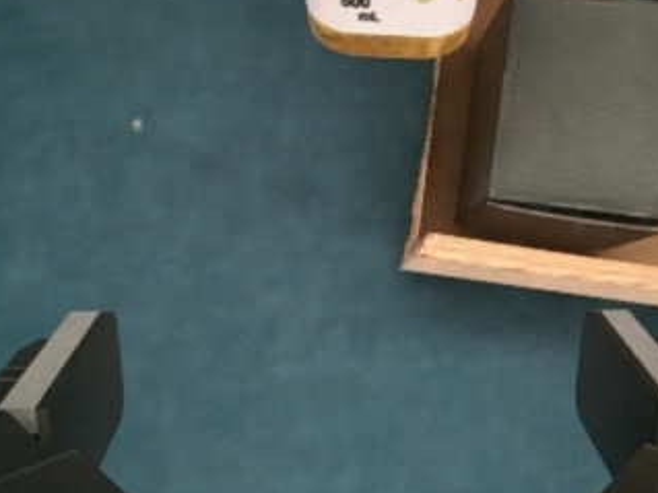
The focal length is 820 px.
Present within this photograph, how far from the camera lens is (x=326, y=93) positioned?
0.472 meters

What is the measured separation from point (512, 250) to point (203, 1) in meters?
0.243

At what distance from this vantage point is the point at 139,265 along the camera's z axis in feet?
1.516

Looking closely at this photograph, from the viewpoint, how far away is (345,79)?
1.553 ft

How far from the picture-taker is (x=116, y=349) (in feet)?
0.489

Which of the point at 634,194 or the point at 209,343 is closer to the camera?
the point at 634,194

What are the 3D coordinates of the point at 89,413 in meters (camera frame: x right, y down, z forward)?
(-0.038, 0.027, 0.132)

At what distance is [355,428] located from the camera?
1.490 ft

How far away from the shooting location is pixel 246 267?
46.2cm

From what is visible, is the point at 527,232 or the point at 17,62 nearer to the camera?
the point at 527,232

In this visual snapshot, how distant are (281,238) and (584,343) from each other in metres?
0.325

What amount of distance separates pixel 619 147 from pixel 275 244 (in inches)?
7.61

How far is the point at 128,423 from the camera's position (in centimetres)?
45.3

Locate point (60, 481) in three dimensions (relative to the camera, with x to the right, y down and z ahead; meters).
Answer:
(-0.028, 0.025, 0.086)

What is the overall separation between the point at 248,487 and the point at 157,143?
0.198 metres

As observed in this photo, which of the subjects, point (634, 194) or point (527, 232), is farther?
point (527, 232)

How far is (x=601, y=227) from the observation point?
38.5 cm
